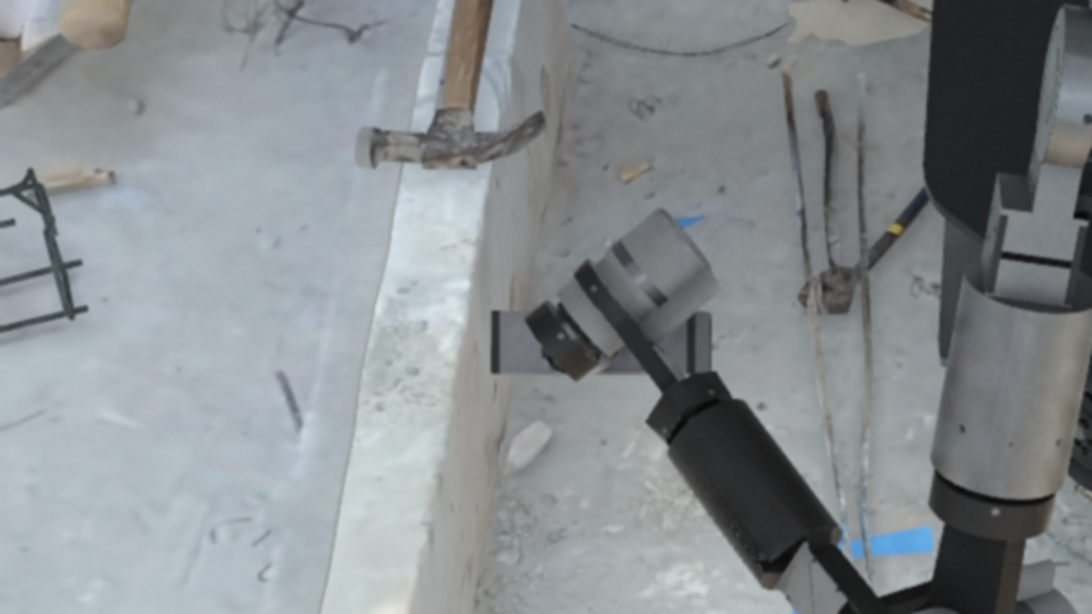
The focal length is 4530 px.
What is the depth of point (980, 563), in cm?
282.3
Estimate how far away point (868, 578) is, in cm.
336.3
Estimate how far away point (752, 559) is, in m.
2.864
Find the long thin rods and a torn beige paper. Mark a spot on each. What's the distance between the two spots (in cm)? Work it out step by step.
Long thin rods: pixel (868, 339), depth ≈ 352.7 cm
Torn beige paper: pixel (833, 15), depth ≈ 380.0 cm
Gap in the image plane ≈ 26.3 cm
Depth gap = 380.0 - 352.7 = 27.3 cm
Total distance = √(gap in the image plane² + depth gap²) = √(26.3² + 27.3²) = 37.9 cm
